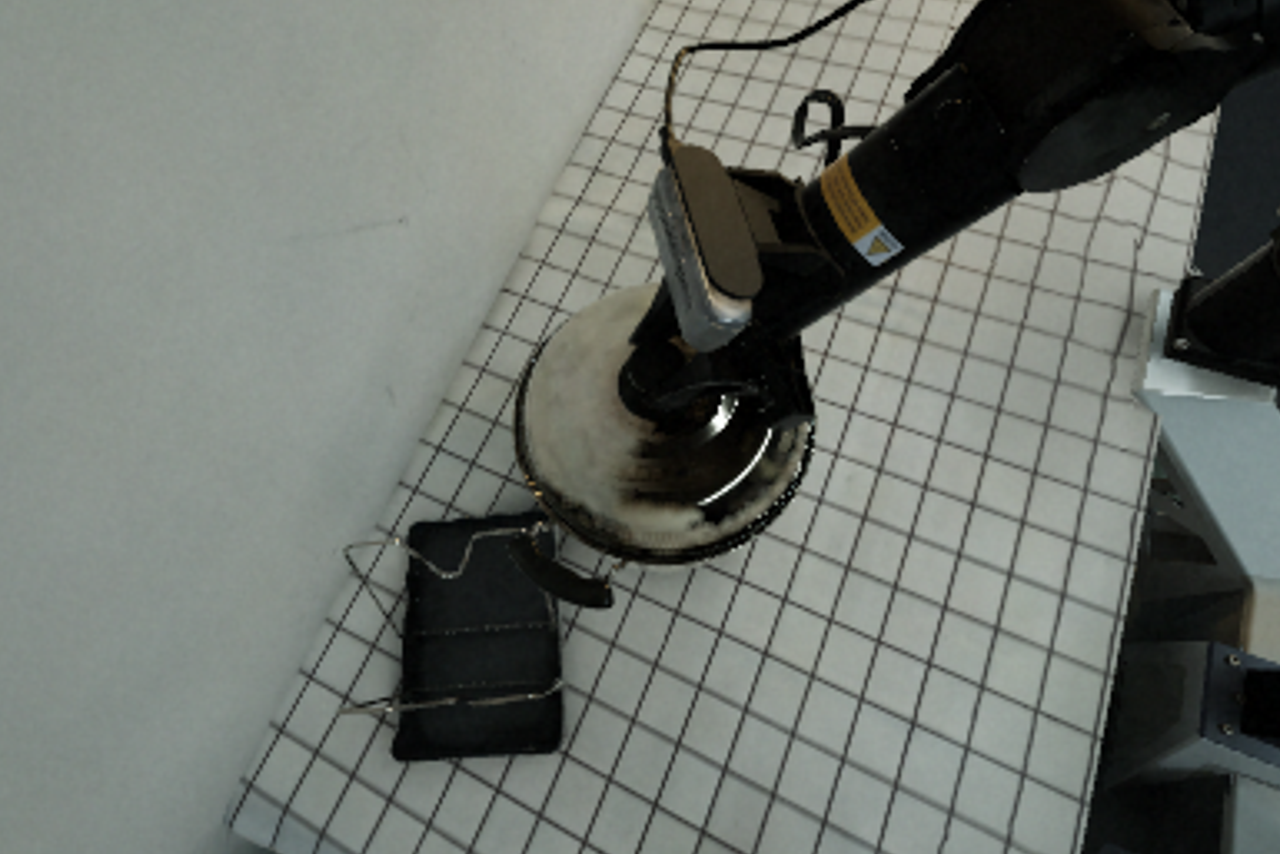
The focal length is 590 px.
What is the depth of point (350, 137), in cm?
39.3
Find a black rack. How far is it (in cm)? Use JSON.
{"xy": [470, 589], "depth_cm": 54.6}
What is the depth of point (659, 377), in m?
0.367
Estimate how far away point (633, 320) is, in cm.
42.5
